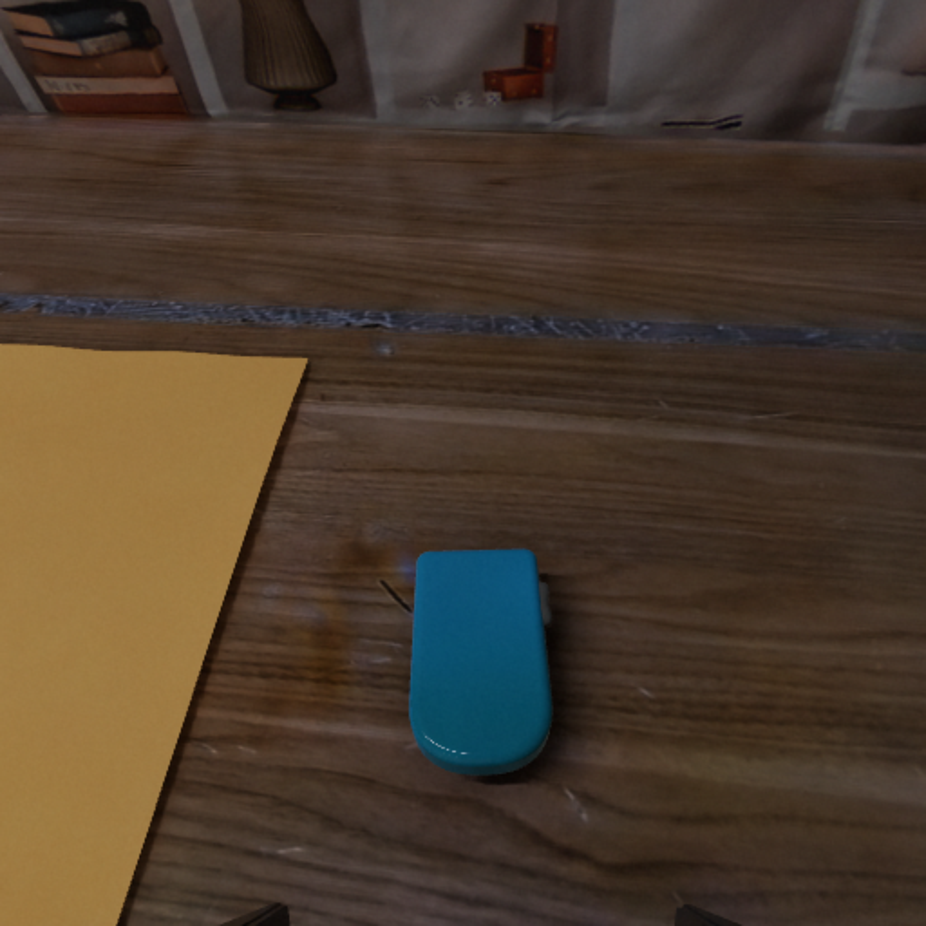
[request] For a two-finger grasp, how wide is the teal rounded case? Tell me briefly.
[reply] About 5.2 centimeters, judging by the image.
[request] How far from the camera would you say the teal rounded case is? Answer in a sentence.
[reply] I'd say 26.4 centimeters.
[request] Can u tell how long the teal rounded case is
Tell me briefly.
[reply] 9.0 centimeters, roughly.
